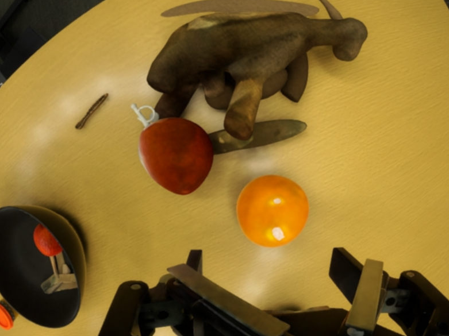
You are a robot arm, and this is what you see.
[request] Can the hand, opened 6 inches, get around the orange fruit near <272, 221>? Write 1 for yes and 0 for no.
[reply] 1
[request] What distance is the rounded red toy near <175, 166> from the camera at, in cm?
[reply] about 20.7 centimetres
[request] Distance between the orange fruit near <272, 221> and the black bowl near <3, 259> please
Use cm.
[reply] about 37.5 centimetres
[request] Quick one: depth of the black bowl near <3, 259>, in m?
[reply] about 0.265 metres
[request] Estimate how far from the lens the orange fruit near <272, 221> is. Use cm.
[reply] about 23.4 centimetres
